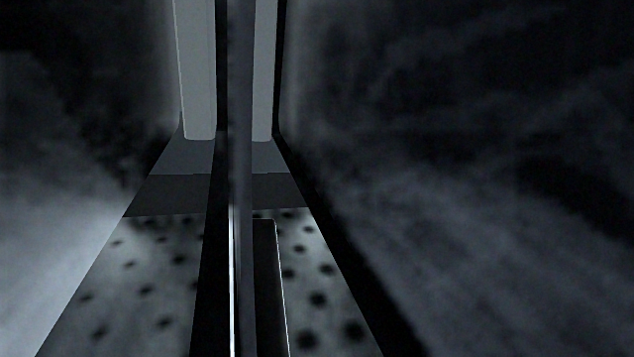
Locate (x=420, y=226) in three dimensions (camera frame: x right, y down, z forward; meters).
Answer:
(0.013, 0.006, 0.034)

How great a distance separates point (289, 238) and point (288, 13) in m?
0.087

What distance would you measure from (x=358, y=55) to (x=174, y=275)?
6.1 centimetres

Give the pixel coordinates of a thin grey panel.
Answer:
(222,256)

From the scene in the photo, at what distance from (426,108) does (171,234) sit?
0.071 meters

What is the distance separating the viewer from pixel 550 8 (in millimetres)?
20

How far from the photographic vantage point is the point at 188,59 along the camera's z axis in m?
0.091

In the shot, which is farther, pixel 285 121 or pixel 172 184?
pixel 285 121

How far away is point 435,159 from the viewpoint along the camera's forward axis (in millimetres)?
31

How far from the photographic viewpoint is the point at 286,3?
4.27 inches

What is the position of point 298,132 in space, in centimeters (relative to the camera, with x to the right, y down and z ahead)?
(-0.6, -1.6, 9.1)

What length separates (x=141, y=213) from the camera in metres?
0.076

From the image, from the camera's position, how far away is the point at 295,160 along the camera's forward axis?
9.3 cm

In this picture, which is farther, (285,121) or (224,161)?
(285,121)

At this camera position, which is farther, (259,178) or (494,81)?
(259,178)

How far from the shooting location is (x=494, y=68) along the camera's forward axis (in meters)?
0.024

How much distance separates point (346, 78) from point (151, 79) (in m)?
0.055

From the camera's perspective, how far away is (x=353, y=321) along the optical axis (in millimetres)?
55
